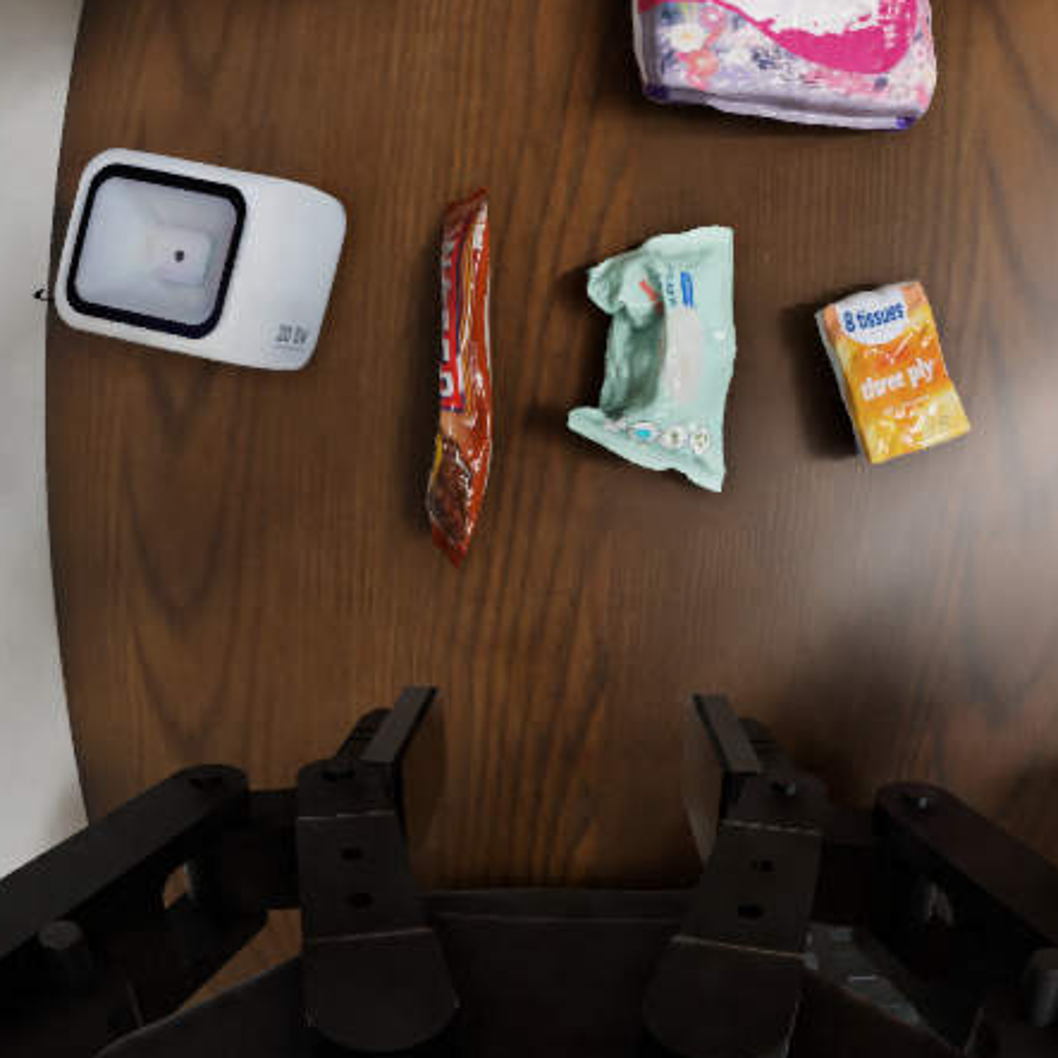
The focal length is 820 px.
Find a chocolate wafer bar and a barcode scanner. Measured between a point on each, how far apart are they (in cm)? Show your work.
Chocolate wafer bar: at (466, 368), depth: about 36.2 cm
Barcode scanner: at (182, 266), depth: about 36.8 cm
Difference across the image: about 16.1 cm
Depth difference = 36.8 - 36.2 = 0.6 cm
Distance = sqrt(difference across the image^2 + depth difference^2) = sqrt(16.1^2 + 0.6^2) = 16.1 cm
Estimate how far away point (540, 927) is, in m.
0.079
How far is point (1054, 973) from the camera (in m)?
0.065
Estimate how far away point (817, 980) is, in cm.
7.0
